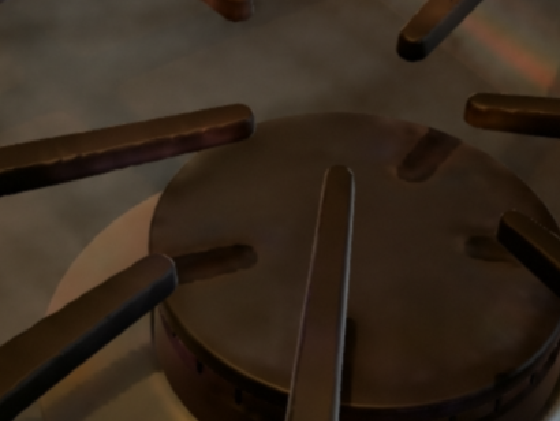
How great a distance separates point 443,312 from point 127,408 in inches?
2.78

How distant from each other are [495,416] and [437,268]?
0.035 meters

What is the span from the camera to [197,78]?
48.6 cm

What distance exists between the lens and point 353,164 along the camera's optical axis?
0.403 metres

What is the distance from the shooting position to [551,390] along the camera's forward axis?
383 millimetres

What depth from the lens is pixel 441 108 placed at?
1.573 feet

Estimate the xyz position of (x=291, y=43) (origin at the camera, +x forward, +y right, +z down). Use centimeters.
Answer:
(50.0, 0.3, -4.7)

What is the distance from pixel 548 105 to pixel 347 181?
0.048m

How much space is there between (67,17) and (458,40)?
0.111 meters

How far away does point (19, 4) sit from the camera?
509 millimetres

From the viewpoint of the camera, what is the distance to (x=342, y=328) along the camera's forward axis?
1.025ft

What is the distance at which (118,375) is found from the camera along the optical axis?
38.8cm

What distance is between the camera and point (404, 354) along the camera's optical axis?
0.362 m

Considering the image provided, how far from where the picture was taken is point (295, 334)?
364 millimetres

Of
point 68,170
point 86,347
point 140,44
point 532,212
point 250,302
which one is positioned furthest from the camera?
point 140,44

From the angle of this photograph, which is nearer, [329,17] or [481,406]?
[481,406]

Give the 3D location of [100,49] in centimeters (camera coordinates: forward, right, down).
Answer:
(49.4, -5.0, -4.5)

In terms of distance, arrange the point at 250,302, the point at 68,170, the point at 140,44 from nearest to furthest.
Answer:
the point at 68,170 → the point at 250,302 → the point at 140,44

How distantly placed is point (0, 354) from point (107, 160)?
0.187 ft

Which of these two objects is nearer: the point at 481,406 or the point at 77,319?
the point at 77,319

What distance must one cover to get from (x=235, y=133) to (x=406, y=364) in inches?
2.29

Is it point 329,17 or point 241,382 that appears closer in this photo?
point 241,382

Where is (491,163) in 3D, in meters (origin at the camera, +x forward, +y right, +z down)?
(0.407, 0.048, -0.011)
